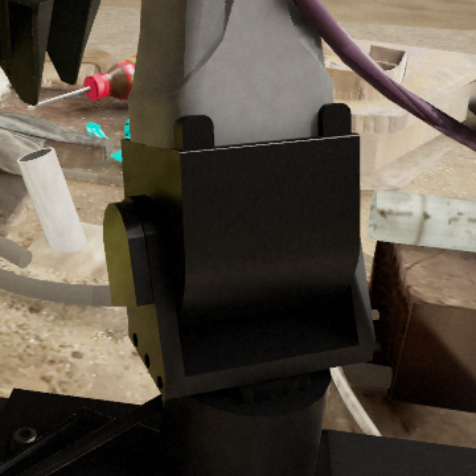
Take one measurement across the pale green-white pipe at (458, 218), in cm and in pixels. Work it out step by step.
True size ≈ 3.2 cm
Edges: (455, 249), (461, 198)
Size in the image = √((461 - 455)² + (249 - 198)²) = 51 px
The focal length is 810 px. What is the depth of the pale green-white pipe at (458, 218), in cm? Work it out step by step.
Depth = focal length · true size / size in the image = 810 · 3.2 / 51 = 50.8 cm
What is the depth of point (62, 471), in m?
0.333
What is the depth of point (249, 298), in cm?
28.0
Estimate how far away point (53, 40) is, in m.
0.614
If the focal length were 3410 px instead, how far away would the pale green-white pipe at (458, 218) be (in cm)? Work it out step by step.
Depth = focal length · true size / size in the image = 3410 · 3.2 / 51 = 214.0 cm
